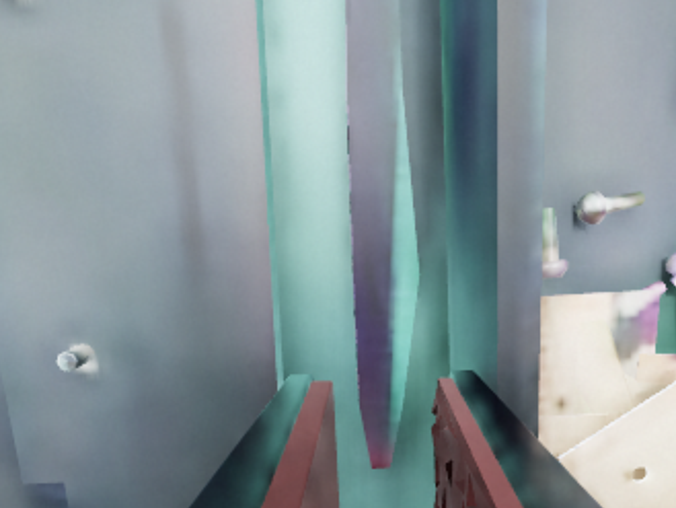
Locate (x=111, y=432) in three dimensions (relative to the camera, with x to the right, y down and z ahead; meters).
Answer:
(-0.038, 0.031, 0.085)

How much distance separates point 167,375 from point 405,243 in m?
0.047

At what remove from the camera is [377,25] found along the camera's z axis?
0.089 metres

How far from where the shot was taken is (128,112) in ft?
0.273

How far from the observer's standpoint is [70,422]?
0.084 m

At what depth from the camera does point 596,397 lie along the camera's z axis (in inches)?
3.42

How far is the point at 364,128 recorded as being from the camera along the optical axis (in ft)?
0.296

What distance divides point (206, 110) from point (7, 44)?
0.028m

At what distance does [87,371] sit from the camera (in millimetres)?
84

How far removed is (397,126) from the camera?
9.0 centimetres

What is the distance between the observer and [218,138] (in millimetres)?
84

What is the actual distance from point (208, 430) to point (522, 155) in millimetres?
65

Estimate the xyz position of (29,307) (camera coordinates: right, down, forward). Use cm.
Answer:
(-4.8, 1.0, 8.4)

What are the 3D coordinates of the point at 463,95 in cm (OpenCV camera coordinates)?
(1.9, -2.1, 7.9)

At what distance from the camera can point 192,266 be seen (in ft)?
0.276
